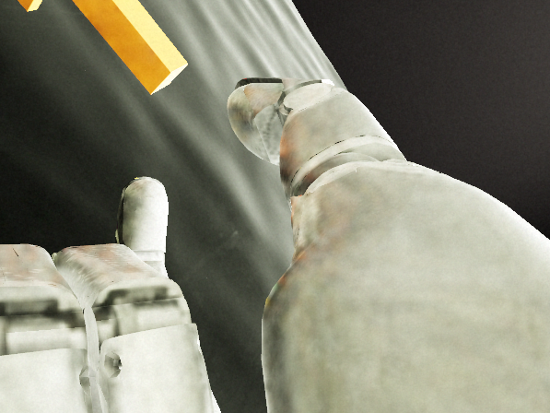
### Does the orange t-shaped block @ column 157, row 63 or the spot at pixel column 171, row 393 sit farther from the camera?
orange t-shaped block @ column 157, row 63

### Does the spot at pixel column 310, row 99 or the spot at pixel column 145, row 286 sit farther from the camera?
spot at pixel column 310, row 99

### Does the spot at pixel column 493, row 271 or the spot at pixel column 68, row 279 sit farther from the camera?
spot at pixel column 68, row 279

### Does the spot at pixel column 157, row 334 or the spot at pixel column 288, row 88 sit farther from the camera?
spot at pixel column 288, row 88

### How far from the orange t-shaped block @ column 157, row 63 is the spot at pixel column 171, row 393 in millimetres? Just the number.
120

